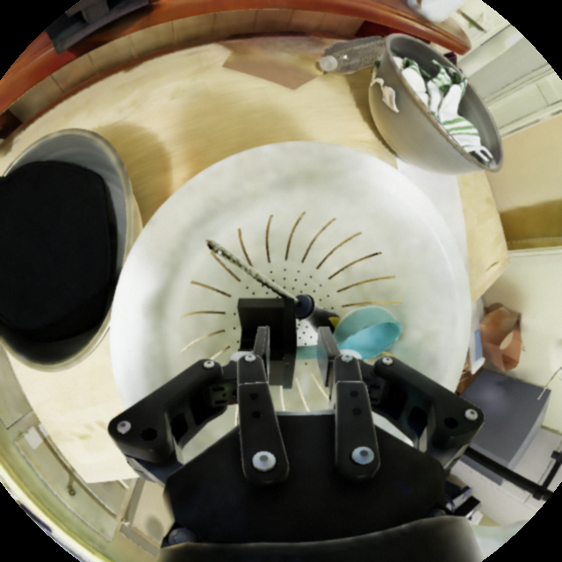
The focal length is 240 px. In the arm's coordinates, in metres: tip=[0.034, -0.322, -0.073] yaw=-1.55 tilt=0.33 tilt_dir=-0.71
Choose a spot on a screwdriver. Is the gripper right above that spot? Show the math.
Screwdriver: pixel (329, 317)
Going straight down, the gripper lands at: (287, 335)
Offset right in the image ≈ 0.055 m
Offset up in the image ≈ 0.003 m
Image right, in the arm's axes = (cos(yaw), sin(yaw)) = (cos(-1.55), sin(-1.55)) = (0.021, -1.000)
Image up, in the arm's axes = (-sin(yaw), cos(yaw)) = (1.000, 0.021)
Move = offset right × image right + offset up × image up = 0.055 × (0.021, -1.000) + 0.003 × (1.000, 0.021) = (0.004, -0.055) m
New position = tip + move = (0.034, -0.322) + (0.004, -0.055) = (0.038, -0.377) m
Length of the move = √(0.004² + (-0.055)²) = 0.055 m
Lined up (within 0.02 m)? 0.055 ≥ 0.02, so no
